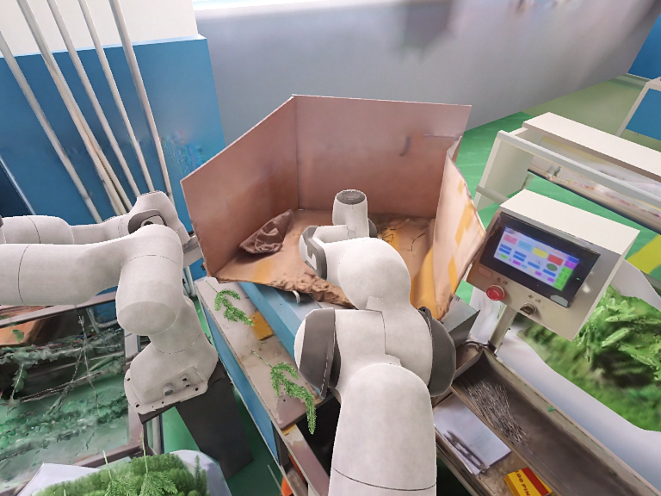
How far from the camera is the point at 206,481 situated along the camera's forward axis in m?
0.96

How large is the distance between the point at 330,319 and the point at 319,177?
846 millimetres

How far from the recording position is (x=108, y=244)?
67.7 cm

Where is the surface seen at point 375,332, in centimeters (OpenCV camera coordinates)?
(5.7, 10.7, 45.7)

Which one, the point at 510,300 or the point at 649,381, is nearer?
the point at 510,300

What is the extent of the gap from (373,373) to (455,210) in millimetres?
675

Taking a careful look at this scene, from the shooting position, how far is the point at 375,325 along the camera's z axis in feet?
1.52

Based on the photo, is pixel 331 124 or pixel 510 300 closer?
pixel 510 300

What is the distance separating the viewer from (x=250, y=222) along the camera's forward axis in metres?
1.10

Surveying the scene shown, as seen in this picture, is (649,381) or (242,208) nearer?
(242,208)

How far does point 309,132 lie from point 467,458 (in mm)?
985

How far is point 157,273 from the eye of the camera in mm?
658

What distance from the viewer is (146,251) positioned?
2.261ft

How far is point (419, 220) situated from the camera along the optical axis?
4.291 feet

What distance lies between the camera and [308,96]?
3.499 ft

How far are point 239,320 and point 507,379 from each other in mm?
746

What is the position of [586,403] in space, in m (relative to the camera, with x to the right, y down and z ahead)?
(0.785, 0.476, 1.108)
